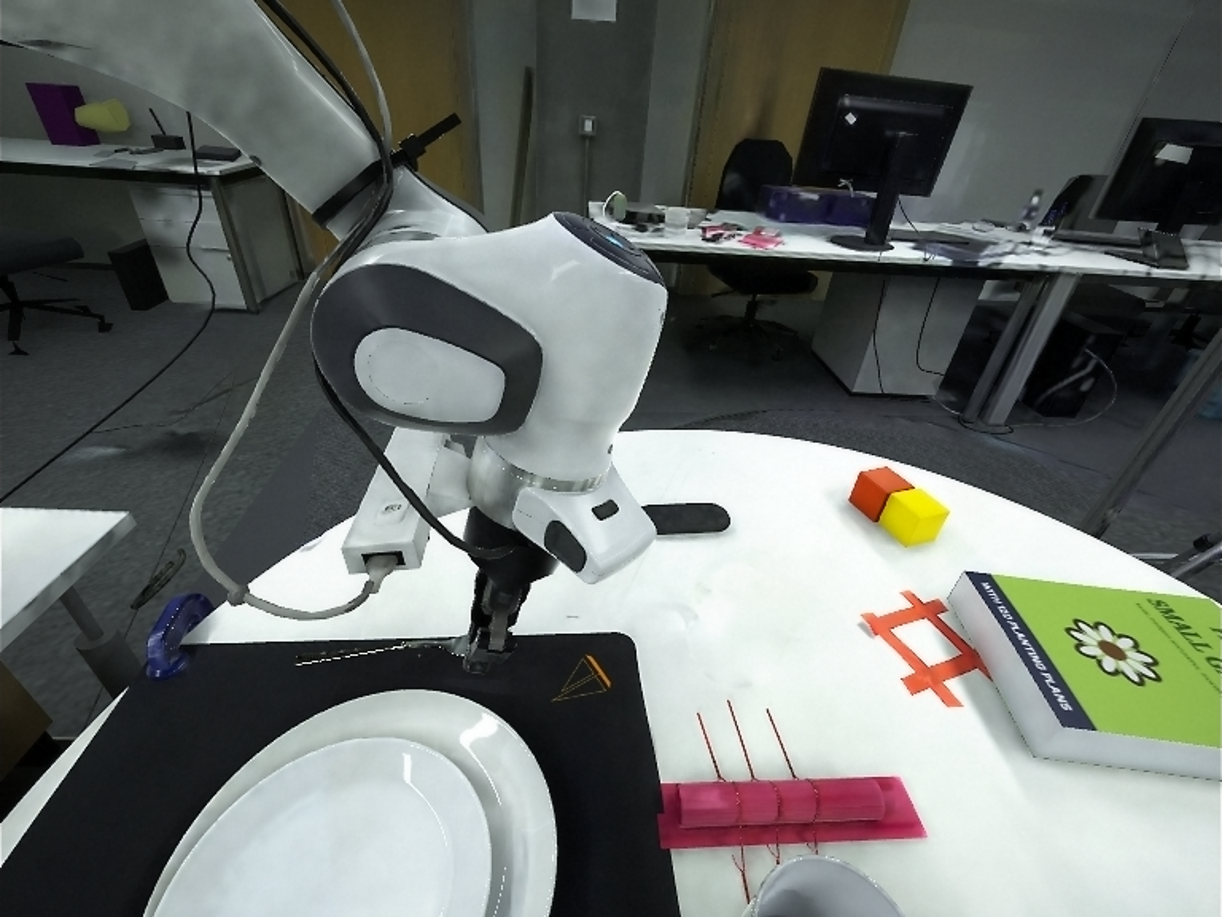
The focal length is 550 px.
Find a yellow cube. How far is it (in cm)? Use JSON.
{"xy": [918, 511], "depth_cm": 65.9}
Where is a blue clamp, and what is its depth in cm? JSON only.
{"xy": [171, 620], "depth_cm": 48.0}
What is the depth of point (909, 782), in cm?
44.0
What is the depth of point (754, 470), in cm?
79.8
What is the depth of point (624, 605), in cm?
57.0
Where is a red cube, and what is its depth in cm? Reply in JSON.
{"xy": [874, 500], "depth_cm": 70.7}
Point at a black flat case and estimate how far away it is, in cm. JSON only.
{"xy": [715, 513], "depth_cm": 69.1}
